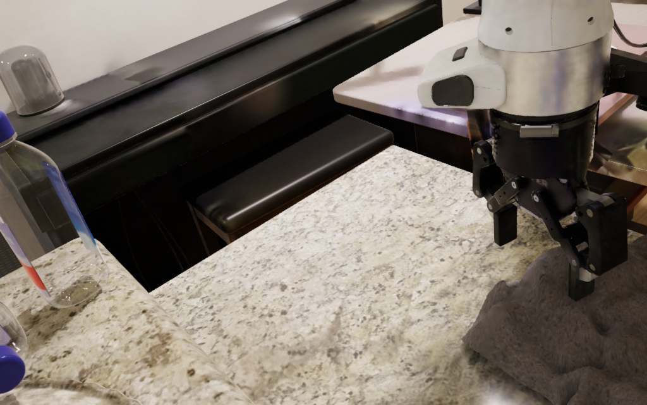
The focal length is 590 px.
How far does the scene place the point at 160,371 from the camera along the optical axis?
1.474 ft

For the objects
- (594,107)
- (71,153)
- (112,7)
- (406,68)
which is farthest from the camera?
(112,7)

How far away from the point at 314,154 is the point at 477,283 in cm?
110.7

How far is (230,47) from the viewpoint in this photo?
172.8 centimetres

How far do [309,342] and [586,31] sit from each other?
385 mm

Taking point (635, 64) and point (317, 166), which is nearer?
point (635, 64)

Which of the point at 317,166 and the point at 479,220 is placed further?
the point at 317,166

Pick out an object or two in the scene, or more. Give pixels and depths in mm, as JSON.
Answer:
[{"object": "gray domed cylinder", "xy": [29, 73], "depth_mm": 1505}, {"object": "clear water bottle", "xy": [61, 231], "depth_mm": 502}]

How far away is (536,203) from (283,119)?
1727 millimetres

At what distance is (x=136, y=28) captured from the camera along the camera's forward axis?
1.773m

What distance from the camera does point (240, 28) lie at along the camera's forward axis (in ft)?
6.111

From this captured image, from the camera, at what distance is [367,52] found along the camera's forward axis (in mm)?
1799

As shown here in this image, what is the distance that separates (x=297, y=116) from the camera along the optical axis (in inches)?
85.66

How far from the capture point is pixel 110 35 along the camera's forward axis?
1.733m

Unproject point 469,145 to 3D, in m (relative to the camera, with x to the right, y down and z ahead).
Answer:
(0.266, -0.103, 1.084)

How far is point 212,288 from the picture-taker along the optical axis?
709 mm

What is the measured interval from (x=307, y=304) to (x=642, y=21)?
2.894ft

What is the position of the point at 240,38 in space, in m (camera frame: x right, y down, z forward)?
(-0.249, -0.491, 1.776)
